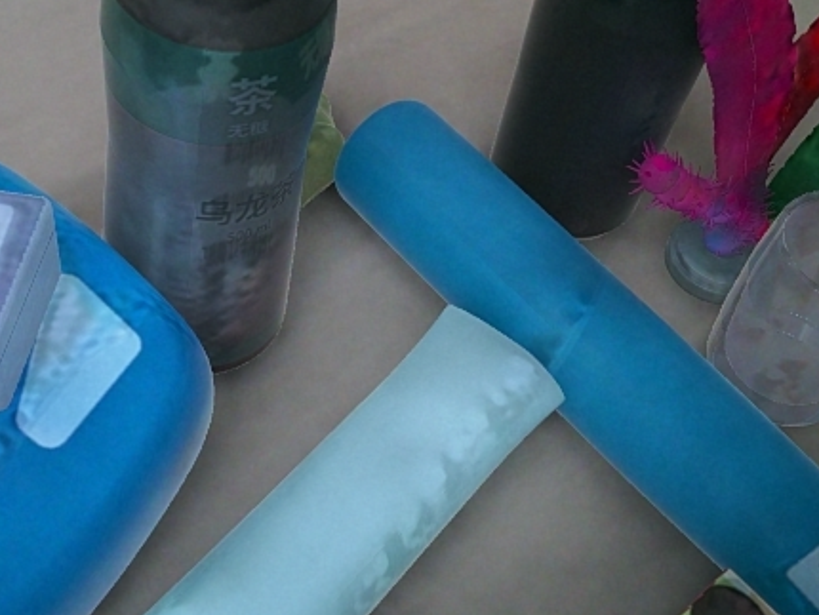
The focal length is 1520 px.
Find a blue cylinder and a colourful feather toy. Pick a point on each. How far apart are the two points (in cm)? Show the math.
Blue cylinder: at (759, 513), depth: about 45.9 cm
Colourful feather toy: at (751, 75), depth: about 49.7 cm
Offset across the image: about 13.8 cm
Depth offset = 49.7 - 45.9 = 3.8 cm
Total distance = sqrt(offset across the image^2 + depth offset^2) = sqrt(13.8^2 + 3.8^2) = 14.3 cm
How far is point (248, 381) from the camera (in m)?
0.511
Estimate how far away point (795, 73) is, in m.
0.532
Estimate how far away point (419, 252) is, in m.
0.520
